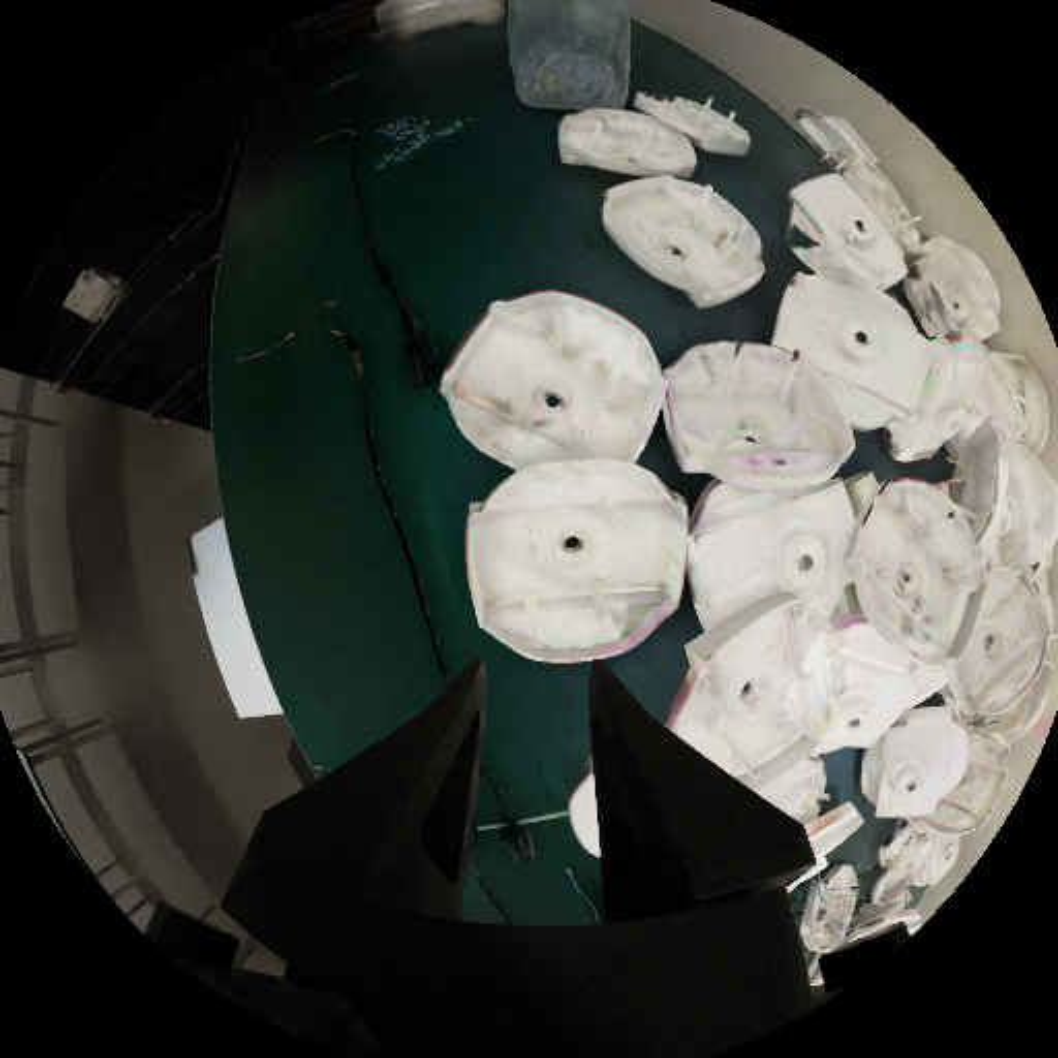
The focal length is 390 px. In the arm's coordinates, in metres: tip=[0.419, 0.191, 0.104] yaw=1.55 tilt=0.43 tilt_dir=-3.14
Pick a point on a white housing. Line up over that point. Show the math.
White housing: at (620, 608)
Where the gripper would land: (542, 613)
Offset right in the picture ≈ 0.041 m
Offset up in the picture ≈ 0.002 m
Picture right, in the arm's axes = (cos(yaw), sin(yaw)) = (cos(1.55), sin(1.55)) = (0.021, 1.000)
Picture up, in the arm's axes = (-sin(yaw), cos(yaw)) = (-1.000, 0.021)
Move = offset right × picture right + offset up × picture up = 0.041 × (0.021, 1.000) + 0.002 × (-1.000, 0.021) = (-0.001, 0.041) m
Target = tip + move = (0.419, 0.191) + (-0.001, 0.041) = (0.418, 0.232) m
Distance to move = √((-0.001)² + 0.041²) = 0.041 m
Already lined up (within 0.02 m)? 0.041 ≥ 0.02, so no
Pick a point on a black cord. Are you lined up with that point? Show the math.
Black cord: at (397, 527)
Where the gripper would land: (542, 613)
Offset right in the picture ≈ -0.085 m
Offset up in the picture ≈ 0.044 m
Picture right, in the arm's axes = (cos(yaw), sin(yaw)) = (cos(1.55), sin(1.55)) = (0.021, 1.000)
Picture up, in the arm's axes = (-sin(yaw), cos(yaw)) = (-1.000, 0.021)
Move = offset right × picture right + offset up × picture up = -0.085 × (0.021, 1.000) + 0.044 × (-1.000, 0.021) = (-0.046, -0.084) m
Target = tip + move = (0.419, 0.191) + (-0.046, -0.084) = (0.373, 0.107) m
Distance to move = √((-0.046)² + (-0.084)²) = 0.096 m
Lined up (within 0.02 m)? 0.096 ≥ 0.02, so no
